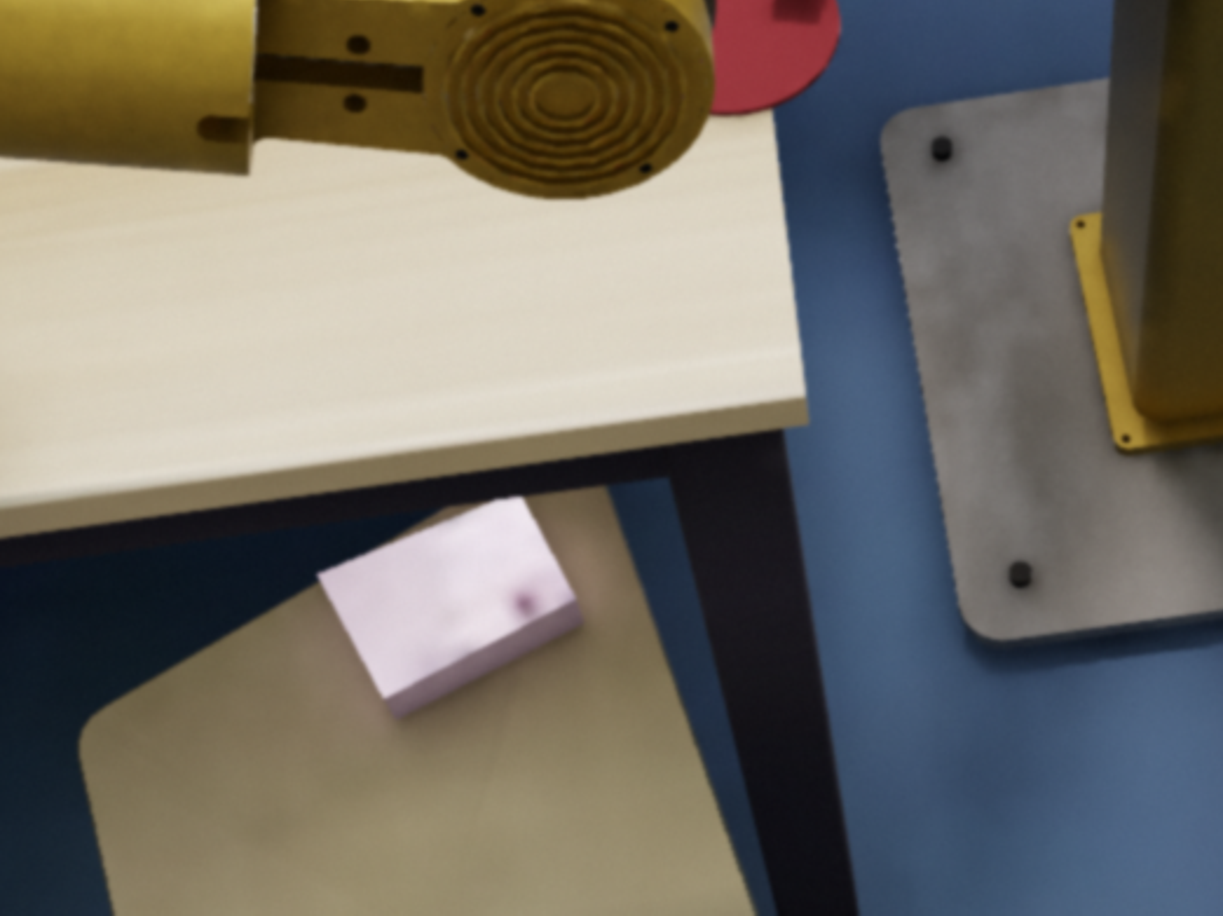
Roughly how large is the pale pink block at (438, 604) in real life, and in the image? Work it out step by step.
Actual span ~ 11.2 cm
Opposite edges: (356, 647), (549, 548)
Span in pixels = sqrt((549 - 356)**2 + (647 - 548)**2) = 217 px
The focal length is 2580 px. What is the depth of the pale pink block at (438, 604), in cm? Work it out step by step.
Depth = focal length * actual span / span in pixels = 2580 * 11.2 / 217 = 133.2 cm
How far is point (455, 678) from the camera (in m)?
1.33
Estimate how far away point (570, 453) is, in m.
1.07
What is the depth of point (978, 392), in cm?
183.6
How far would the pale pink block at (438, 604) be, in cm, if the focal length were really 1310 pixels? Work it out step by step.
Depth = focal length * actual span / span in pixels = 1310 * 11.2 / 217 = 67.6 cm
